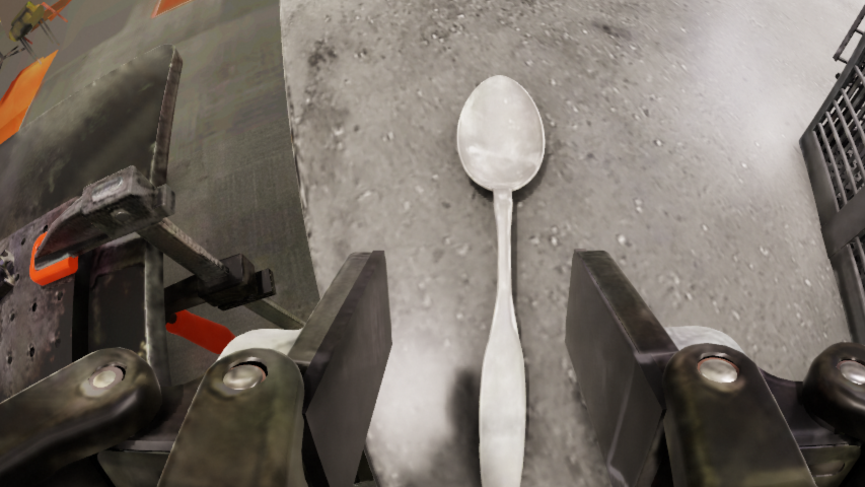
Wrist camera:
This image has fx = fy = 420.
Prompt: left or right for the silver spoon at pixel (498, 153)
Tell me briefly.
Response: For the silver spoon, it's right.

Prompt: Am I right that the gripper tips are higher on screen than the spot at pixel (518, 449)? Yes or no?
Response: Yes.

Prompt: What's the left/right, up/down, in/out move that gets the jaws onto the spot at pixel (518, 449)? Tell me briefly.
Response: You'd move 14 millimetres right, 68 millimetres down and 16 millimetres forward.

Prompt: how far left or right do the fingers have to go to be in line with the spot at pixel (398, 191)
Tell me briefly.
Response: 33 millimetres left, more or less.

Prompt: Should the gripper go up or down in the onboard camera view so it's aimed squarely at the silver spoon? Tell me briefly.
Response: Head up to aim at the silver spoon.

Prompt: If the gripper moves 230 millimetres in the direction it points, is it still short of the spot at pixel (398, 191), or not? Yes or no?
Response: no

